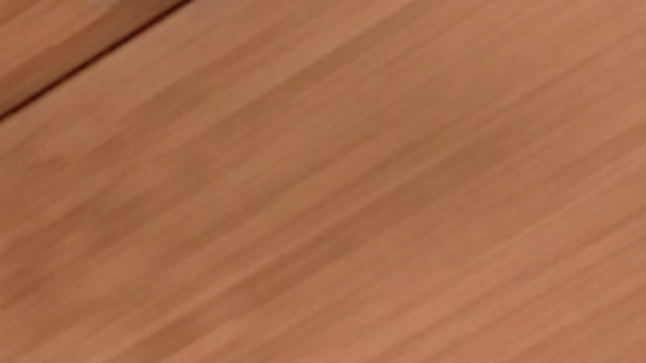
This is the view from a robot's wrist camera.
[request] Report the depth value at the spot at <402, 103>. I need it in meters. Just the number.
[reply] 0.285
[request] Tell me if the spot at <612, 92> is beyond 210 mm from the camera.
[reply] yep
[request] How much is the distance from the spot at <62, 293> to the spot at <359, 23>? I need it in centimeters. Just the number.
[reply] 7.0
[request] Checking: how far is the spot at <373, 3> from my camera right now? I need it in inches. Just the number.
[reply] 11.0
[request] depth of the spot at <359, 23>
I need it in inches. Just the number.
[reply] 11.0
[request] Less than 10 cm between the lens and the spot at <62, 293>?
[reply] nope
